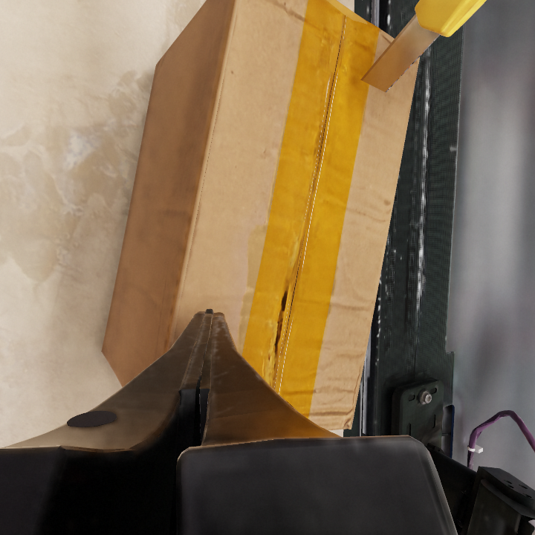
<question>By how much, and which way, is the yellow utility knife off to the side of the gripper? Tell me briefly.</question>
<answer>7.5 cm right or so.</answer>
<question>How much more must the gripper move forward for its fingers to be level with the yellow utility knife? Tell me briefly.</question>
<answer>8.8 cm along the approach axis.</answer>
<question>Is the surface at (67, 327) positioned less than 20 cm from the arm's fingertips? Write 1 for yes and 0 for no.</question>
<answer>1</answer>
